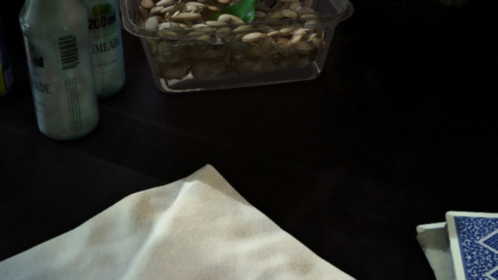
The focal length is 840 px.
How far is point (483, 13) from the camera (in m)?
0.815
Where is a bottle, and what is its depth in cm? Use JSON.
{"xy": [68, 109], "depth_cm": 62.4}
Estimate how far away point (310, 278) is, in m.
0.502
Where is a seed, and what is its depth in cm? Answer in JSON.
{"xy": [187, 16], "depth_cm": 70.0}
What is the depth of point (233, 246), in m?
0.526
